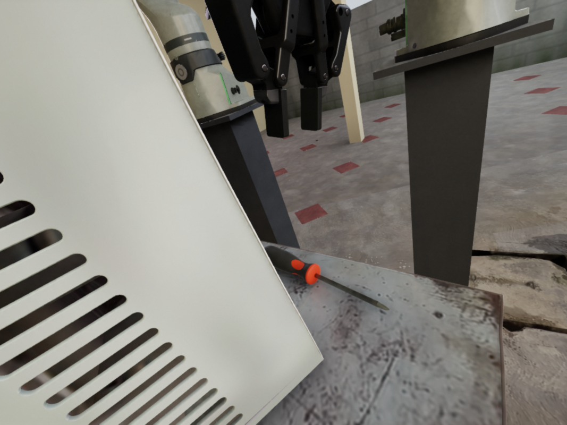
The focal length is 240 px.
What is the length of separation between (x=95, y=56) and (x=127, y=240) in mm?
71

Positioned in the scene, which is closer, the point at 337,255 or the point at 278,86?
the point at 278,86

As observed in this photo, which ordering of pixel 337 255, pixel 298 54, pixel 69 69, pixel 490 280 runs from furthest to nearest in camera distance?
pixel 337 255
pixel 490 280
pixel 298 54
pixel 69 69

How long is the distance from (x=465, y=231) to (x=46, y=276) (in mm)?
733

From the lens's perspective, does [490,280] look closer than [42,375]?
No

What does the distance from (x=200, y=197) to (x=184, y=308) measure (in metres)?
0.062

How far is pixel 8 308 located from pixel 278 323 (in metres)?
0.131

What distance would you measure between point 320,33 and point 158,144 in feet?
0.545

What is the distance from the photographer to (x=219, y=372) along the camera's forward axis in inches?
5.93

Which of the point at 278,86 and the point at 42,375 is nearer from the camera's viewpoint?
the point at 278,86

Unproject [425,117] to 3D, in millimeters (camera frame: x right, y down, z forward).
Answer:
(283, -188, 459)

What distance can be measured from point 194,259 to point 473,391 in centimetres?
22.2

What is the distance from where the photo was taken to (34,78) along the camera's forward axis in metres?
0.080

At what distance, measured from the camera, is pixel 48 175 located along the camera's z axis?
0.287ft

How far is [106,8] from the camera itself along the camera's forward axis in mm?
83

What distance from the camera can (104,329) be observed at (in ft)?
0.363

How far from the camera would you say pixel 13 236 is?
0.286ft

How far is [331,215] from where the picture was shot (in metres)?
1.909

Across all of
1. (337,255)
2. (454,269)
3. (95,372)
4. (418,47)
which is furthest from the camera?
(337,255)

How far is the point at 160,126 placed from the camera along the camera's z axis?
10.1cm

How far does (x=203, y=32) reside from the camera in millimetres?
579

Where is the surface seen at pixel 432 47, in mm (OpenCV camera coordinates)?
(240, -265, 371)

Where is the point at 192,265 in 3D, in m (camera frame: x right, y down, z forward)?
(-0.047, 0.028, 0.125)
